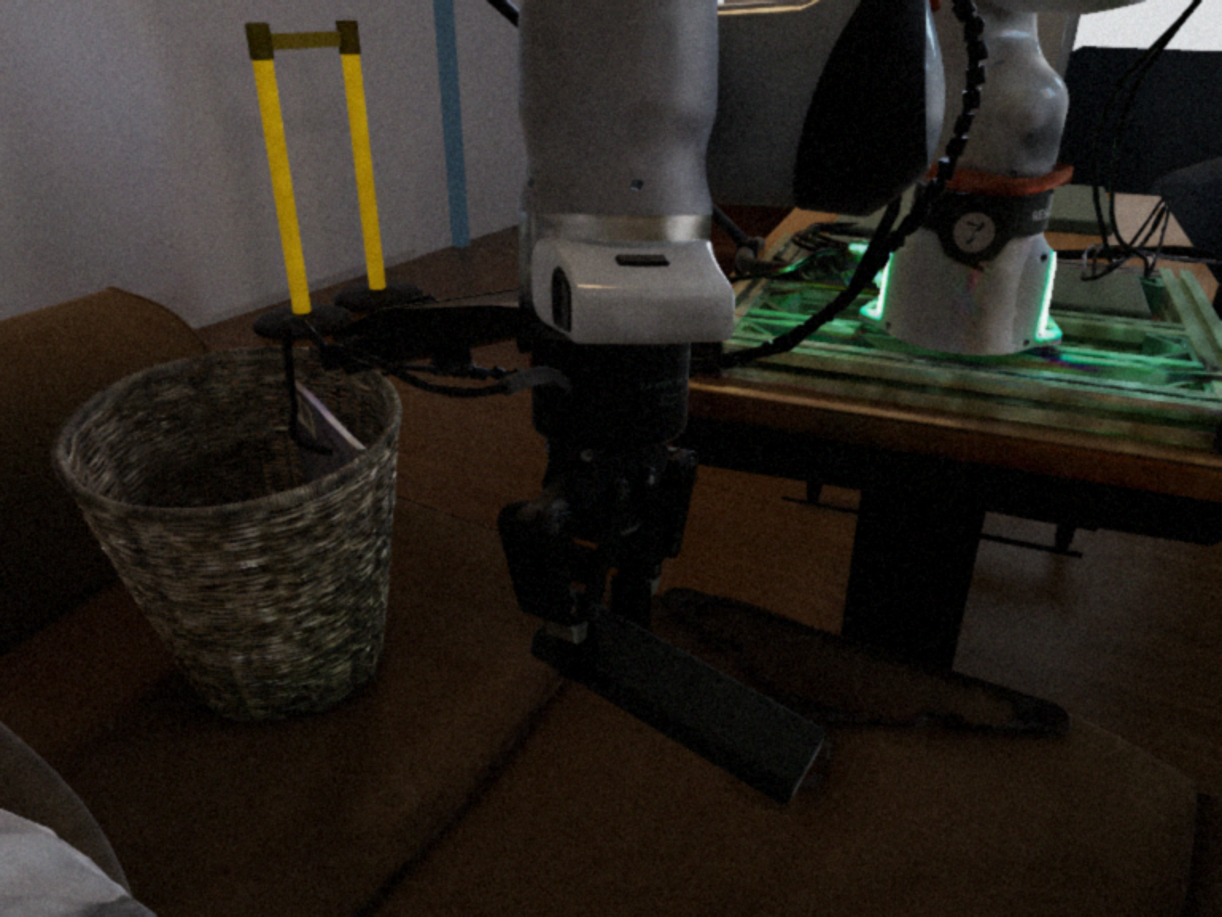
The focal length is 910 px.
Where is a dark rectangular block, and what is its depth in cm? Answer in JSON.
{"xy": [712, 698], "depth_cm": 44.9}
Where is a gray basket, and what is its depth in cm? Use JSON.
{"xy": [223, 671], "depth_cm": 78.8}
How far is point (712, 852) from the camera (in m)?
0.73
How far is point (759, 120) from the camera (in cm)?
41.7
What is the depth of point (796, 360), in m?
0.88
